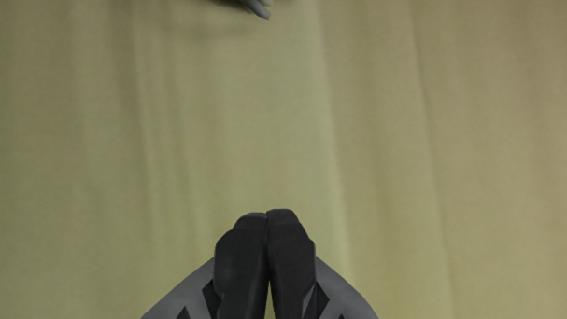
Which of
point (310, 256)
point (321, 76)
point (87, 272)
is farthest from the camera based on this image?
point (321, 76)

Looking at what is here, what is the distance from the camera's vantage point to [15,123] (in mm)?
214

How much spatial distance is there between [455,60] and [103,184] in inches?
4.07

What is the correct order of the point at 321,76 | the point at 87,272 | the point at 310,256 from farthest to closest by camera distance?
the point at 321,76, the point at 87,272, the point at 310,256

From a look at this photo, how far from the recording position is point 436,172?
0.759ft

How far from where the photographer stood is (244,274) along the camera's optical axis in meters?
0.12

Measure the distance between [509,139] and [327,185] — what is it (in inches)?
2.17

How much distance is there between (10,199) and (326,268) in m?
0.11

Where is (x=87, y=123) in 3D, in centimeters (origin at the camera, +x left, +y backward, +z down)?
(4.9, -21.7, -0.9)

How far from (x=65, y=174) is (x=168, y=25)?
0.158 ft

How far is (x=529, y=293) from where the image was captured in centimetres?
22.7

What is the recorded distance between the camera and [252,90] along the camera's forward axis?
22.8 cm

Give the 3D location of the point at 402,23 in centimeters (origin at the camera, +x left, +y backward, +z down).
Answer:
(-3.4, -24.1, -3.8)

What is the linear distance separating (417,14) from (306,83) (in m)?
0.04

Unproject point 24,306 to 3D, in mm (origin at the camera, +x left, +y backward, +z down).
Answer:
(61, -203, 35)

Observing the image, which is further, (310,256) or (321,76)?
(321,76)

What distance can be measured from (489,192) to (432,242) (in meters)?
0.02

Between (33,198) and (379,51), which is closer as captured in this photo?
(33,198)

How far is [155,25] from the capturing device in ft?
0.74

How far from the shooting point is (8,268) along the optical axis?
0.20 m

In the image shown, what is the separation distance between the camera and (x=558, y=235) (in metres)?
0.23

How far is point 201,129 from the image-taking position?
0.22 m
